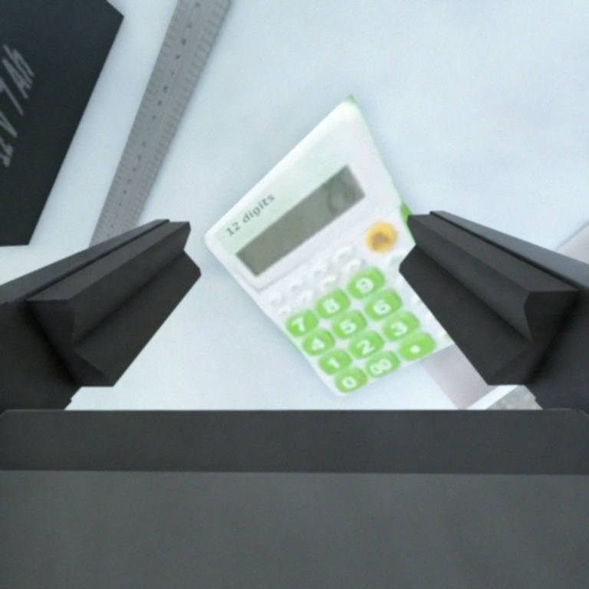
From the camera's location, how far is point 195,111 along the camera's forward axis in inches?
7.22

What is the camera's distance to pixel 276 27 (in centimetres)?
16.0

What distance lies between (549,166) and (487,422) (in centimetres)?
19.4

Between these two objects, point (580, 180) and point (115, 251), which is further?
point (580, 180)

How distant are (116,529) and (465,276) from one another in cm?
7.1

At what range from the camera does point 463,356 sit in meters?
0.177

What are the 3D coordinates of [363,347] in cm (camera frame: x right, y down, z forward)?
(4.5, 3.5, 17.5)

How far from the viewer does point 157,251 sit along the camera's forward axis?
2.86 inches

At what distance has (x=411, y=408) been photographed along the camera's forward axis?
198mm

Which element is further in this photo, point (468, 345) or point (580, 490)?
point (468, 345)

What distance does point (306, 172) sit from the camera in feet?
0.457

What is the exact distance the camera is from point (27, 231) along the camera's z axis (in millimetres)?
238

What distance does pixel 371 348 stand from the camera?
0.174 metres

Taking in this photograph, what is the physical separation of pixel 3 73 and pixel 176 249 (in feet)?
0.613

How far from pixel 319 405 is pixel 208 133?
8.69 inches

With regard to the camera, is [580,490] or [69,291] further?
[69,291]

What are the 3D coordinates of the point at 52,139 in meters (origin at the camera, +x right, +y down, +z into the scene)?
(-0.182, -0.117, 0.199)
